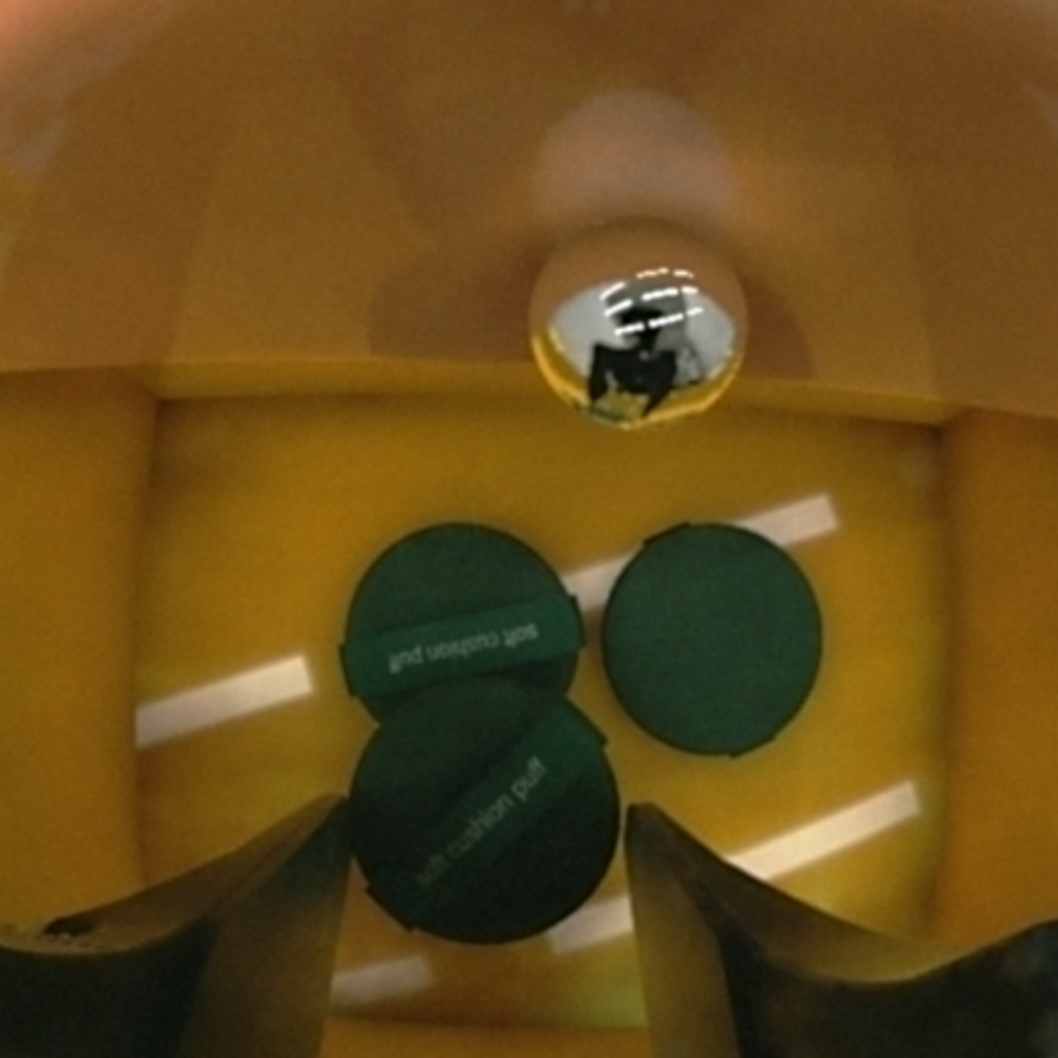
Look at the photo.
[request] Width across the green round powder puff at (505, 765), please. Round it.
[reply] 2 in
